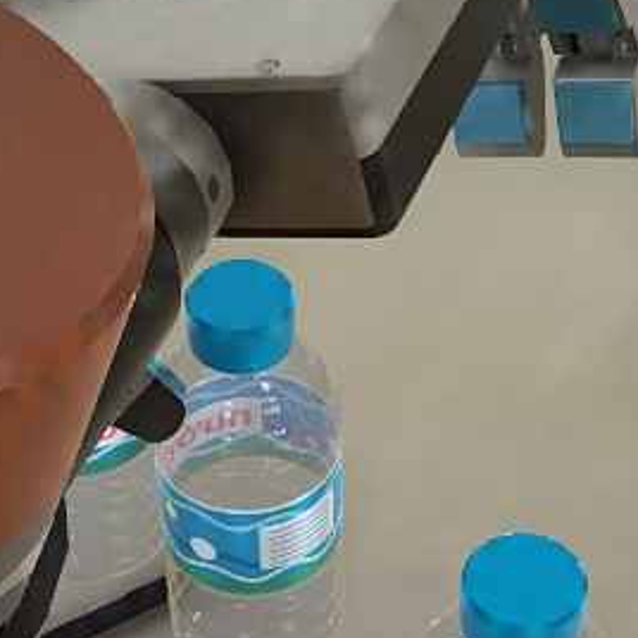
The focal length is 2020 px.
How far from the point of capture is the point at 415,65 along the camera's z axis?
408mm

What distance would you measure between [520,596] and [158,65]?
169 millimetres

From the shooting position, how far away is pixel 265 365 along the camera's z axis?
569 millimetres

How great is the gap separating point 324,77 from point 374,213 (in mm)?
31

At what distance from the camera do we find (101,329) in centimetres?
21.1

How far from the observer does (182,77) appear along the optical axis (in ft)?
1.29

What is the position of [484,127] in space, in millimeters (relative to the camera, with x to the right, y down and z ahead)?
(49, -57, 600)

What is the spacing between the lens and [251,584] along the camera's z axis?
2.018 ft

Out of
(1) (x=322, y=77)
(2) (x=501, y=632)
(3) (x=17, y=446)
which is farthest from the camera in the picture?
(2) (x=501, y=632)

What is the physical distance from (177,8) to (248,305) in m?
0.16

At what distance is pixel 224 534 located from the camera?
0.60 meters

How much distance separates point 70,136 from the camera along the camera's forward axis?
227 millimetres

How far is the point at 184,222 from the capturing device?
38.3 cm

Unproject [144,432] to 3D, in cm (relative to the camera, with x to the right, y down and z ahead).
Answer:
(-4.7, 3.1, 54.5)

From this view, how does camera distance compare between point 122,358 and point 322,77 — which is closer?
point 122,358

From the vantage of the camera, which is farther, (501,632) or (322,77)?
(501,632)

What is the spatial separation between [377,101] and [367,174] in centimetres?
1.4
